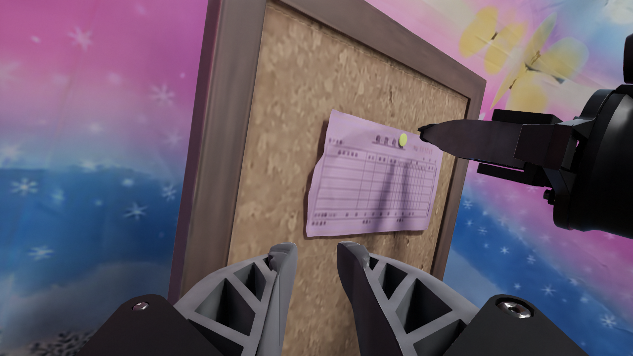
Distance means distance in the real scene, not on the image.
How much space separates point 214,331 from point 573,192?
184mm

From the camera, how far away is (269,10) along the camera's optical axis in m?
0.179

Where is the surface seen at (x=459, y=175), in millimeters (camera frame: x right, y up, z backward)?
(152, 2, -362)

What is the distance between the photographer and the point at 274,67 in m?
0.188

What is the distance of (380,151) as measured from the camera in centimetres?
26.4

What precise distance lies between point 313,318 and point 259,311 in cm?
19.7

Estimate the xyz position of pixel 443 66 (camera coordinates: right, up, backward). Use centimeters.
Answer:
(11.1, 9.8, -29.8)

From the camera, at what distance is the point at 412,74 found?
0.905 ft

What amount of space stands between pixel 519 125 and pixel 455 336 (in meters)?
0.162

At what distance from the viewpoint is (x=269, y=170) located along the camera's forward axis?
0.651 ft

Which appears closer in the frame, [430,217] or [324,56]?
[324,56]

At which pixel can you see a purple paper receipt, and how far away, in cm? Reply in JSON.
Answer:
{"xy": [370, 181], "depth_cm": 26.1}

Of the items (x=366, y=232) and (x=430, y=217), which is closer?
(x=366, y=232)

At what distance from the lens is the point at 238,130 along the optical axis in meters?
0.176

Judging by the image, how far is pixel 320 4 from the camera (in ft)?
0.642

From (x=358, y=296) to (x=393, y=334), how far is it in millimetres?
33

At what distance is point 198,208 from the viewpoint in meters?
0.169

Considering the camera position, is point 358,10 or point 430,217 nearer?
point 358,10
